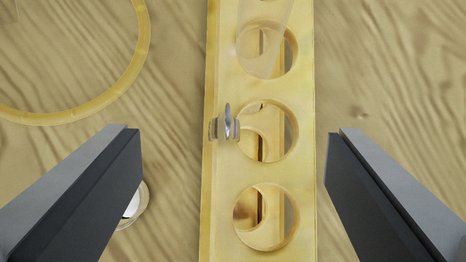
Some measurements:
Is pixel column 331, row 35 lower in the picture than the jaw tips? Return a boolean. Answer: False.
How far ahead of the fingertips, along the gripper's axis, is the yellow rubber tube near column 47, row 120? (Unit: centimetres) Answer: Close to 17.8 cm.
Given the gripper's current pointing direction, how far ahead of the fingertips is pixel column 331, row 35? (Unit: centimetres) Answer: Approx. 24.5 cm.
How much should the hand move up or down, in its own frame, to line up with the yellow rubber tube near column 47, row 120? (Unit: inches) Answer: Move the gripper 1.9 in down.
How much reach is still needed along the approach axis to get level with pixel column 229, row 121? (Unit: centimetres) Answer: 1.6 cm forward.
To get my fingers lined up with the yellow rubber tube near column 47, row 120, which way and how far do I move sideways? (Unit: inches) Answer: From here, 5.4 in to the left.
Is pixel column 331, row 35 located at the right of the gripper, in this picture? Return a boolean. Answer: true
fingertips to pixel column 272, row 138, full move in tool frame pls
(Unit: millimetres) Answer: It's 23 mm to the right, 48 mm down and 143 mm forward.
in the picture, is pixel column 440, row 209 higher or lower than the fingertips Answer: In the picture, pixel column 440, row 209 appears lower than the fingertips.
